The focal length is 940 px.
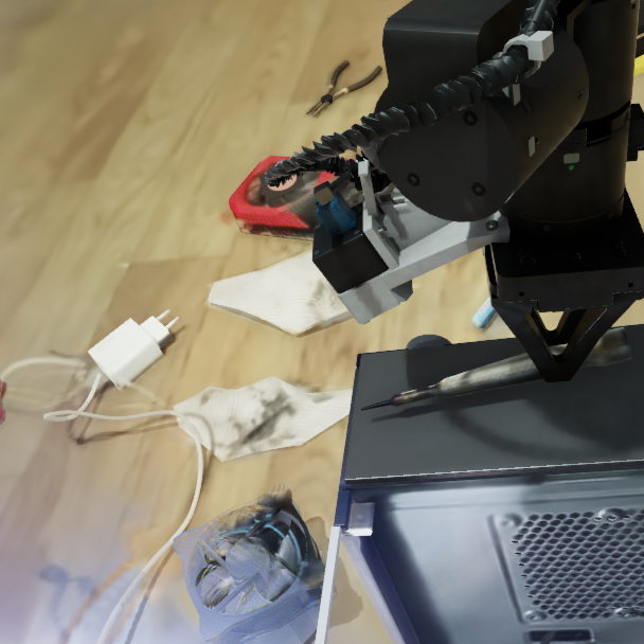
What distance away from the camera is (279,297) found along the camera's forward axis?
92.7cm

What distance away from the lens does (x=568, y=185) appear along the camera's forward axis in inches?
15.40

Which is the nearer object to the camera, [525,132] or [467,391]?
[525,132]

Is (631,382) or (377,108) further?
(631,382)

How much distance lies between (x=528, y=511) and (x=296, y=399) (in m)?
0.374

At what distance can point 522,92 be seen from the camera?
0.310 meters

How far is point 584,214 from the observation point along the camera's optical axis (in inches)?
15.77

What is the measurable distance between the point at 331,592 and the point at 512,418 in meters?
0.131

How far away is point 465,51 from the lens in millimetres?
294

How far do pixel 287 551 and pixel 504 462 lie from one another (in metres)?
0.245

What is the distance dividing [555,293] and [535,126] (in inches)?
4.09

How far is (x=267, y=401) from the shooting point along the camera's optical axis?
0.845 metres

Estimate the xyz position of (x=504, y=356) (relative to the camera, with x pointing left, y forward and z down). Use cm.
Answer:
(-10.2, 52.7, 1.9)

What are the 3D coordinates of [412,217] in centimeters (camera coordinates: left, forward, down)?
(-4.2, 43.3, -4.8)

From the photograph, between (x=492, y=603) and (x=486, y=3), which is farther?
(x=492, y=603)

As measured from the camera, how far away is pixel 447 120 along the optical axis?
1.029 ft

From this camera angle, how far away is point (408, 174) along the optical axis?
33.8 cm
